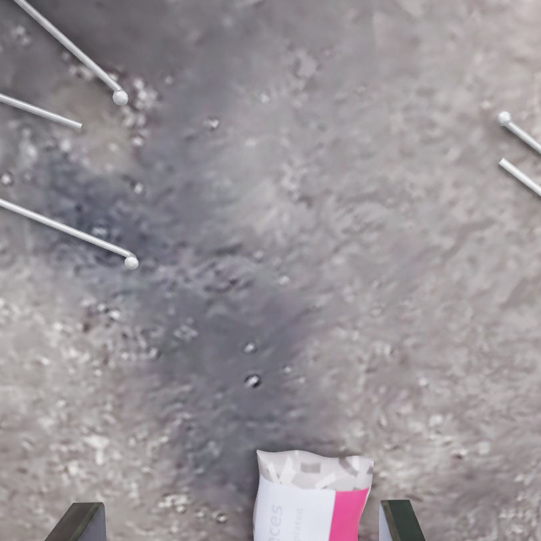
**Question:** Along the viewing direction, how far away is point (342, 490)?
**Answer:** 27.7 centimetres

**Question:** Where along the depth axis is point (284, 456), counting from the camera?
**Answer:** 28.1 centimetres

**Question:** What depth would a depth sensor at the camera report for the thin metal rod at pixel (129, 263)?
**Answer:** 24.9 centimetres

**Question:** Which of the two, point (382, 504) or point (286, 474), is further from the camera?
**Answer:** Point (286, 474)

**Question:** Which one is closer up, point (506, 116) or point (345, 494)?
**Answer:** Point (506, 116)

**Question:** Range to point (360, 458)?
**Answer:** 28.1 centimetres

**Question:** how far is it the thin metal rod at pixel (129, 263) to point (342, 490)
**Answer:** 12.8 centimetres

